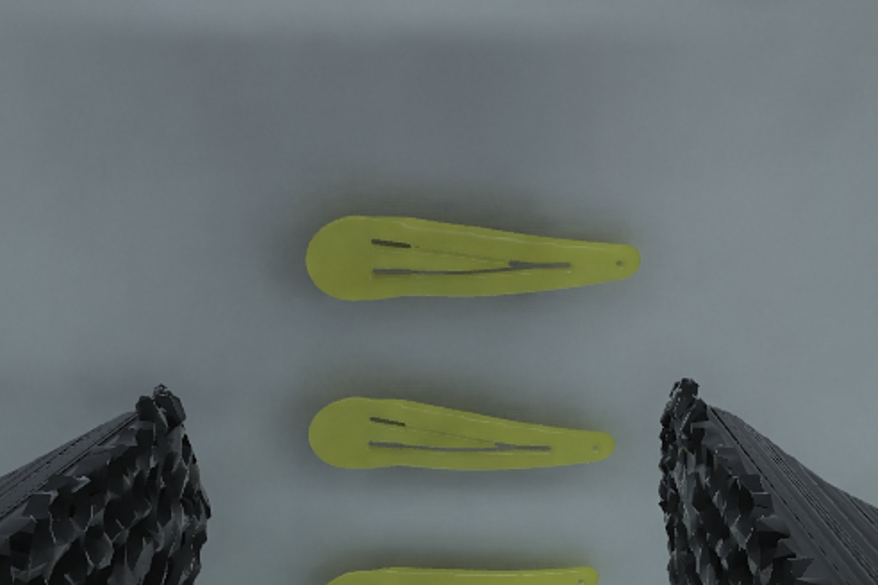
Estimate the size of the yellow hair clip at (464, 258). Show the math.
Physical size ≈ 4.5 cm
Opposite edges: (305, 258), (640, 258)
Apparent size = 640 - 305 = 335 px
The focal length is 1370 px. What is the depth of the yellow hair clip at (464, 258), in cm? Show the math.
Distance = focal length * physical size / apparent size = 1370 * 4.5 / 335 = 18.4 cm
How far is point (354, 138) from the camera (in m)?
0.18
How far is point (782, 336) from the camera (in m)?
0.19
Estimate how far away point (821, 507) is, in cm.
10.3
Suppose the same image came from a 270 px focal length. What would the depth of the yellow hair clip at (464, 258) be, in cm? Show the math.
Distance = focal length * physical size / apparent size = 270 * 4.5 / 335 = 3.6 cm
